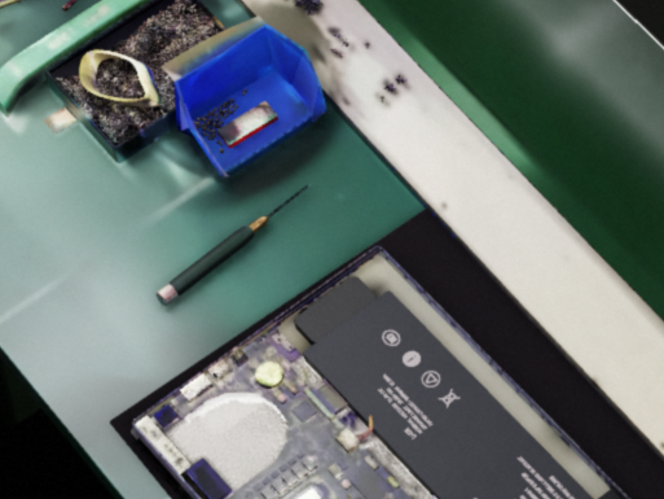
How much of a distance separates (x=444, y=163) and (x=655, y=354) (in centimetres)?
24.2

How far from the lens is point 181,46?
2569mm

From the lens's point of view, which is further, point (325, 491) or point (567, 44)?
point (567, 44)

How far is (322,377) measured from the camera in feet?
7.831

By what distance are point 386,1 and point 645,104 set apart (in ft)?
0.786

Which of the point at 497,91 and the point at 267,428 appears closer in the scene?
the point at 267,428

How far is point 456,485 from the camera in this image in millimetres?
2319

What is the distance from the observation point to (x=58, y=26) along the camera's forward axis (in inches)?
103.09

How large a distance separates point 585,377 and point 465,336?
0.096 meters

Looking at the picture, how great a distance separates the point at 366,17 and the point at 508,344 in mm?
331

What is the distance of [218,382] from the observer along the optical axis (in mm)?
2394

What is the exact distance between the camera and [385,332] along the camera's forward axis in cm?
239.7

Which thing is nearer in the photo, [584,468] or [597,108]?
[584,468]

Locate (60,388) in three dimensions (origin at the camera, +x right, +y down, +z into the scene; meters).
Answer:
(-0.209, 0.106, 2.428)

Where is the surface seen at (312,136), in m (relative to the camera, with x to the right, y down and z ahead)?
(-0.016, -0.090, 2.531)

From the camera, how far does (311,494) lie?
2331 mm

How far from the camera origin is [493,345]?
7.888 ft
